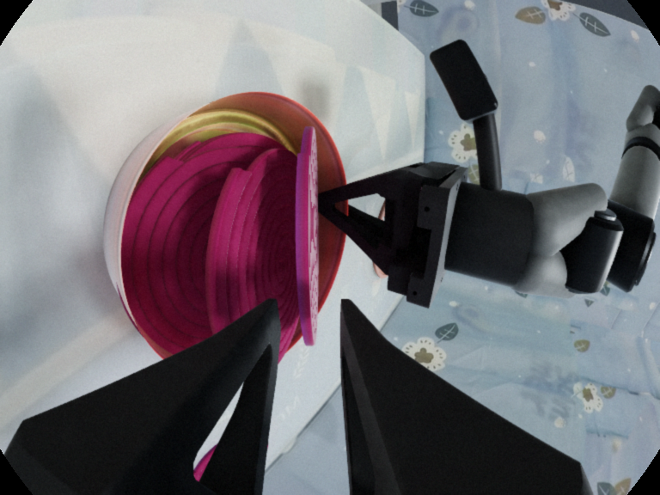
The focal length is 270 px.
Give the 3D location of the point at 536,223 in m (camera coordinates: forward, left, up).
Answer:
(0.110, -0.108, 0.013)

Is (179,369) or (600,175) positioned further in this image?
(600,175)

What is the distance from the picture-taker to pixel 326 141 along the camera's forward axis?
16.3cm

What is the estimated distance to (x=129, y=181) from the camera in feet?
0.255

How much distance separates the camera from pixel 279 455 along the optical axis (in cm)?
30.5

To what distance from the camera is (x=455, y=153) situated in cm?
51.2

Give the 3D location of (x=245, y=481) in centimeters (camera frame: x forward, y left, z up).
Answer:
(4.6, 2.1, -5.9)

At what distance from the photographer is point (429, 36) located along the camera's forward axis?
42.2 centimetres

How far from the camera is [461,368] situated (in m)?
0.427

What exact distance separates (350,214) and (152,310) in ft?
0.494

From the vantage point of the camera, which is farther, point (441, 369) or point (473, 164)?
point (473, 164)

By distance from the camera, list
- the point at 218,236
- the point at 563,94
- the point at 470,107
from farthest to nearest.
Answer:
1. the point at 563,94
2. the point at 470,107
3. the point at 218,236

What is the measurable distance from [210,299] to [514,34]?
0.651 meters

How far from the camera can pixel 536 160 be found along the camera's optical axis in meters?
0.413

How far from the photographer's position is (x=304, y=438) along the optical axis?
1.090 feet

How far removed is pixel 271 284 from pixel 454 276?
62.3 centimetres

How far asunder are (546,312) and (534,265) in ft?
1.998
